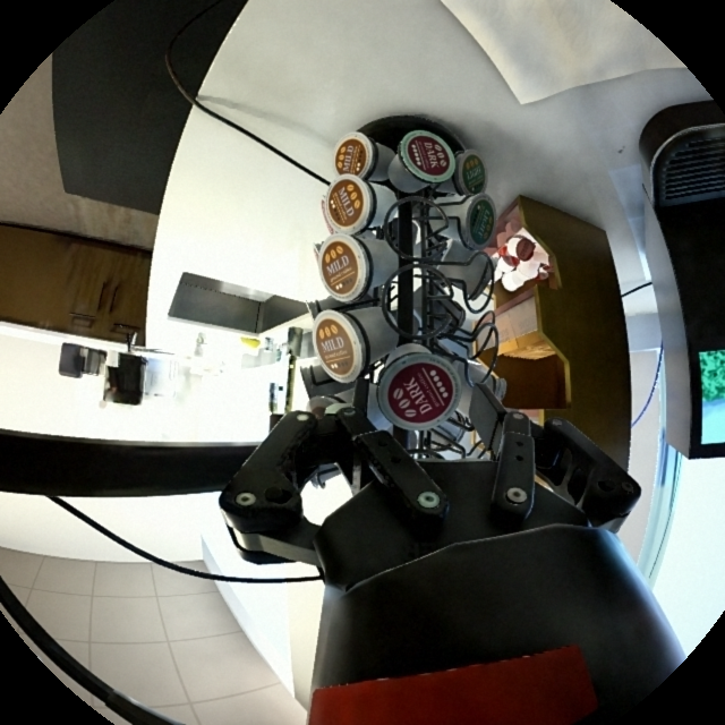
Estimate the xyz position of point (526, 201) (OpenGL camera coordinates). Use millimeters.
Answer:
(210, 207, -310)

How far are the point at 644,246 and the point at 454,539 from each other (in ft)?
1.92

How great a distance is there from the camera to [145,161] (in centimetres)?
104.2

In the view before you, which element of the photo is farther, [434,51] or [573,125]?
[573,125]

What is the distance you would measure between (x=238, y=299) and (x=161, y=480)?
123.5 centimetres

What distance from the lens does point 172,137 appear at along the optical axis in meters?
0.94

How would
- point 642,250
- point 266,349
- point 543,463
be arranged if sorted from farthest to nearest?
1. point 266,349
2. point 642,250
3. point 543,463

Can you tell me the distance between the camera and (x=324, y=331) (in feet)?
0.66

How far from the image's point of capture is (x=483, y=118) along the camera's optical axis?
210mm

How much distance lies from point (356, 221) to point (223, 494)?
0.678ft

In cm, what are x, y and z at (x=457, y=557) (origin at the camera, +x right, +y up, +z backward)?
(1.4, -3.0, -3.8)

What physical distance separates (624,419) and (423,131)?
40.5 centimetres

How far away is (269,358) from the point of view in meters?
1.39

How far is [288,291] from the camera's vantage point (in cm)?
72.1

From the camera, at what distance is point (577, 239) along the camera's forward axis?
1.031 feet

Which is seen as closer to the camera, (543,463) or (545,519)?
(545,519)

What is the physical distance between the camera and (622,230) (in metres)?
0.32
